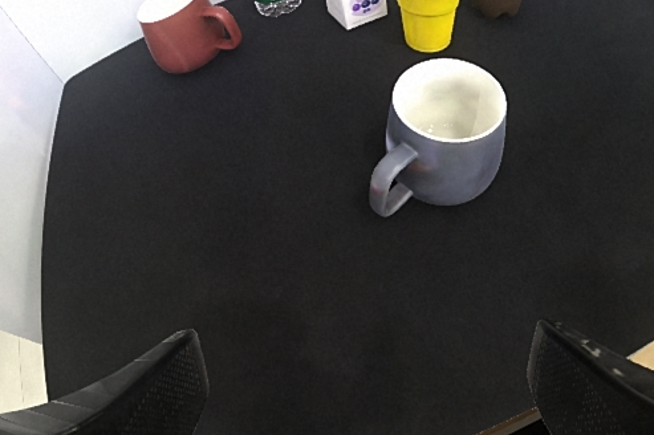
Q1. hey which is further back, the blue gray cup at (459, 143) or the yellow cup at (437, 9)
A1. The yellow cup.

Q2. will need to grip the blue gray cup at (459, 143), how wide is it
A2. ~0.087 m.

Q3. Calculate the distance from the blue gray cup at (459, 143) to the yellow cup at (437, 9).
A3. ~0.187 m.

